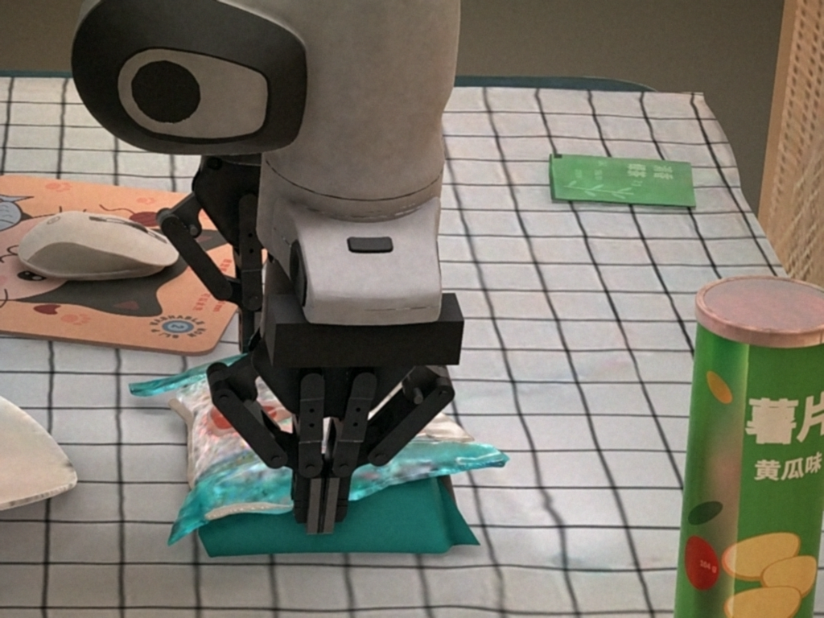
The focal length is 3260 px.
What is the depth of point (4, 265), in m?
2.031
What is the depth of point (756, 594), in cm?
154.2
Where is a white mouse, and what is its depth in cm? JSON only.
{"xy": [150, 252], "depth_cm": 202.0}
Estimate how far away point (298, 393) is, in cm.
162.6
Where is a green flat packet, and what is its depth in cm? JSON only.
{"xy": [634, 173], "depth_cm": 224.9}
